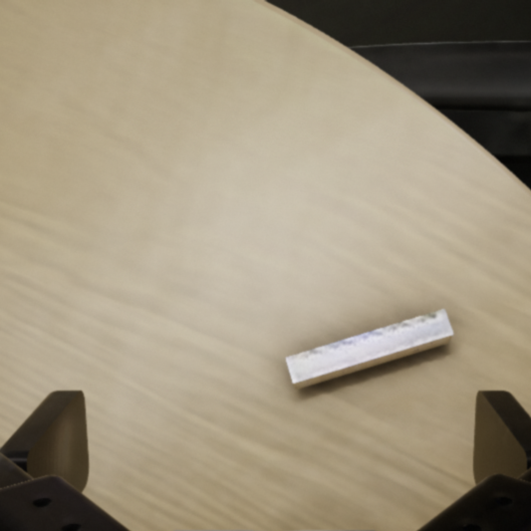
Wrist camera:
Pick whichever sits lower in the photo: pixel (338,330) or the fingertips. the fingertips
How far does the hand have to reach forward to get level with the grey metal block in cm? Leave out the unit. 8.1
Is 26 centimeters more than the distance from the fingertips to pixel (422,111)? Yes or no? yes
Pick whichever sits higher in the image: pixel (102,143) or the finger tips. pixel (102,143)
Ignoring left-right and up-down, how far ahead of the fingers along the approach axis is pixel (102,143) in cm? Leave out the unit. 13.7
